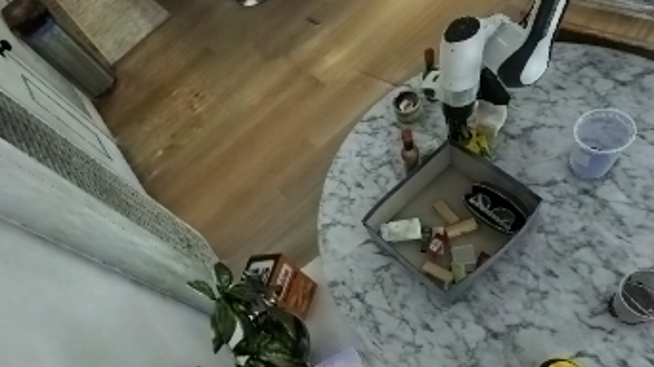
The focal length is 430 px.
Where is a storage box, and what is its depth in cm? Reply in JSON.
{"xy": [456, 169], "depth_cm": 115.6}
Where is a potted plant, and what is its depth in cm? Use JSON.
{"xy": [278, 360], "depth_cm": 88.0}
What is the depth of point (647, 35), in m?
1.088
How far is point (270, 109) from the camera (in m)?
2.534
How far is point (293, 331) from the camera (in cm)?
96.3
